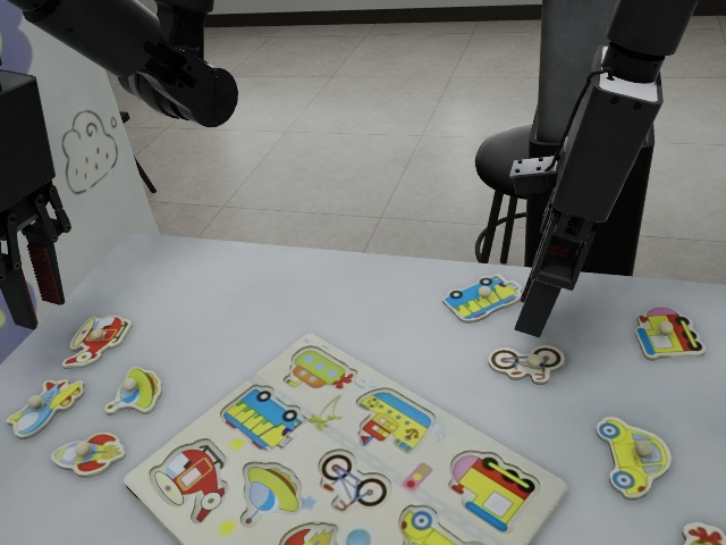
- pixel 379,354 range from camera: 26.1 inches
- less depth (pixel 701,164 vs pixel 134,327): pixel 134,327
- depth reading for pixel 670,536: 18.9 inches
